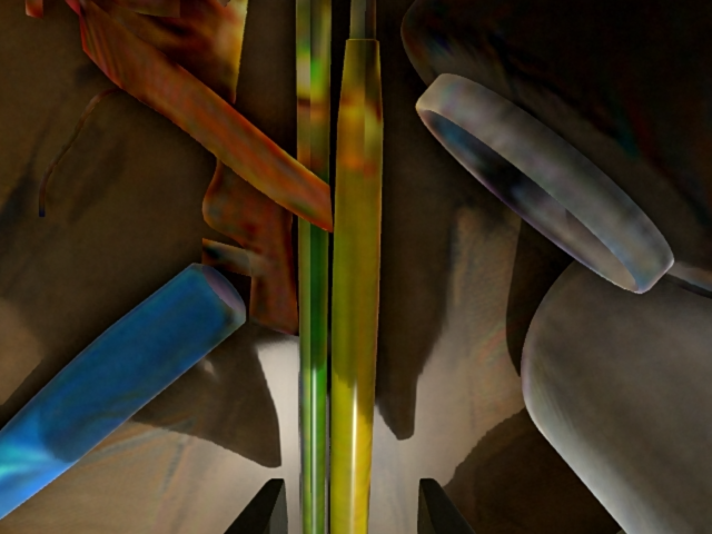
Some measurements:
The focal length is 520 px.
Question: Would the green yellow rod @ [316, 404] be more than 5.9 centimetres from the camera in this shot? Write 1 for yes and 0 for no.
Answer: 1

Question: Would the spot at [446, 170] be more than 7 centimetres from the camera in this shot? Write 1 for yes and 0 for no.
Answer: 1

Question: Would the orange snippets @ [139, 48] be more than 10 centimetres from the camera in this shot? Write 1 for yes and 0 for no.
Answer: 0

